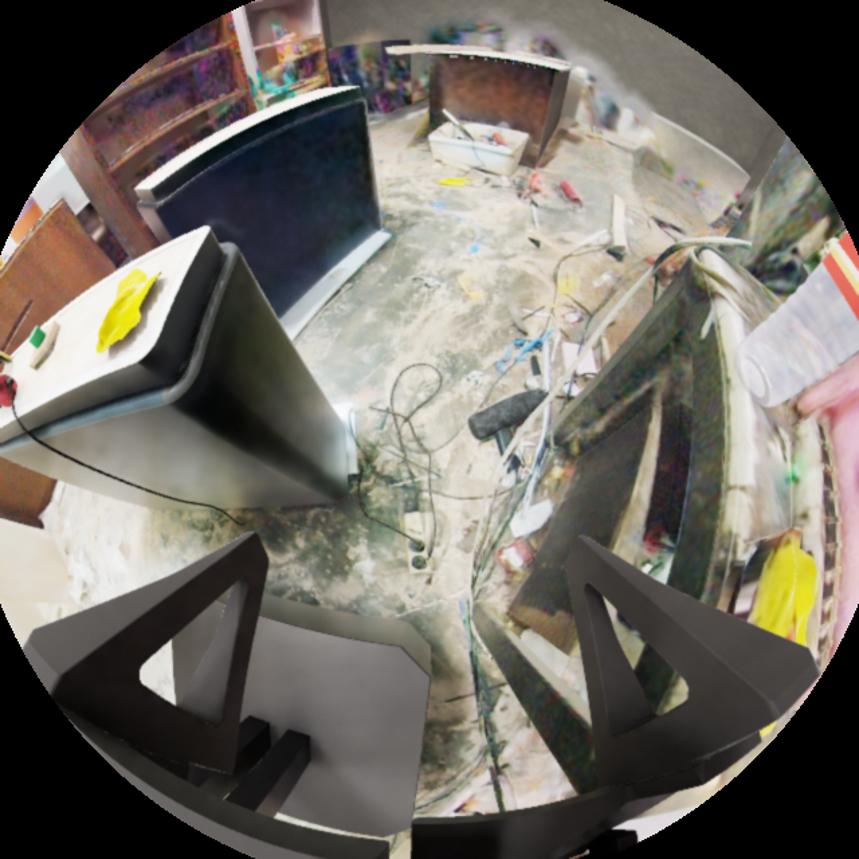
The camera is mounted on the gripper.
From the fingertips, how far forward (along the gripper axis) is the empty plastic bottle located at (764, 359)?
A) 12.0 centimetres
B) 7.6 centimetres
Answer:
B) 7.6 centimetres
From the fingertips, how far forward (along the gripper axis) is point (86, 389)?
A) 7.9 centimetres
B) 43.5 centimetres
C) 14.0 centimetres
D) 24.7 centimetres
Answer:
C) 14.0 centimetres
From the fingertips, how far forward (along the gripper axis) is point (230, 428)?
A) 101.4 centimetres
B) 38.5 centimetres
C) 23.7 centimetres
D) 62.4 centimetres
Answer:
C) 23.7 centimetres
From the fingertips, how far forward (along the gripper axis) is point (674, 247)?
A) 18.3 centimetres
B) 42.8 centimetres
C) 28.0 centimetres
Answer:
C) 28.0 centimetres
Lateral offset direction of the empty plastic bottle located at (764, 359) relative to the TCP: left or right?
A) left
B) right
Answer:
B) right
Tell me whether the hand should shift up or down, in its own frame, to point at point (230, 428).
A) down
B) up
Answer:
A) down
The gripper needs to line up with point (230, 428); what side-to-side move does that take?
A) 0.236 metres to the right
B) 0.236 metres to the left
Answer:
B) 0.236 metres to the left
